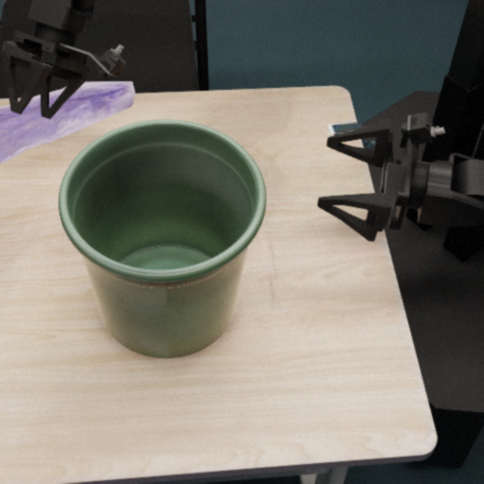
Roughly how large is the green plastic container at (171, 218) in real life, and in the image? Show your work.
True span ≈ 26.4 cm
Edges: (118, 342), (187, 121)
Span in pixels = √((187 − 118)² + (342 − 121)²) = 232 px
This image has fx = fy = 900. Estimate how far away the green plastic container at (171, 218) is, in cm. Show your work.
Depth = focal length × true span ÷ span in pixels = 900 × 26.4 ÷ 232 = 102.4 cm
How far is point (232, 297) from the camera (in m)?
1.012
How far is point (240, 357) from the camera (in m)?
1.050
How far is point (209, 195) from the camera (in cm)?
106.1
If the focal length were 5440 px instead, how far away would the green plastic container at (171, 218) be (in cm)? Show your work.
Depth = focal length × true span ÷ span in pixels = 5440 × 26.4 ÷ 232 = 619.0 cm
